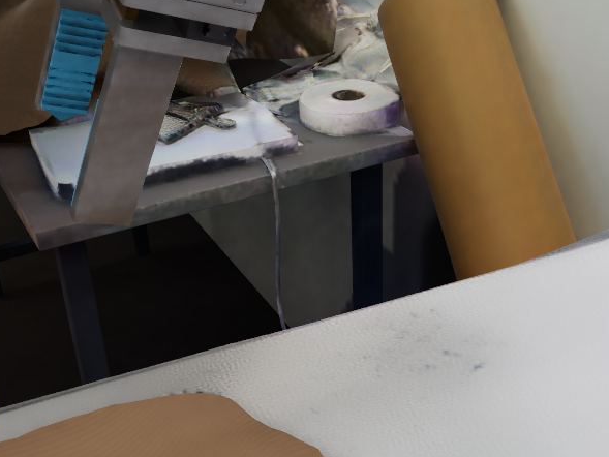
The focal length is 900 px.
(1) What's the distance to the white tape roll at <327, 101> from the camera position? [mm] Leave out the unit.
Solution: 1078
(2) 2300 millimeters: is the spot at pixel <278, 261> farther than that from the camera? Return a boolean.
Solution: false
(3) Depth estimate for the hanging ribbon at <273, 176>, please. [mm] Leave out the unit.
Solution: 963
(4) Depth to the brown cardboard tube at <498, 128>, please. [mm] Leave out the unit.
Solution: 933
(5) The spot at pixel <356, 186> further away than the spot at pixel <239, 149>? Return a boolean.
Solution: true
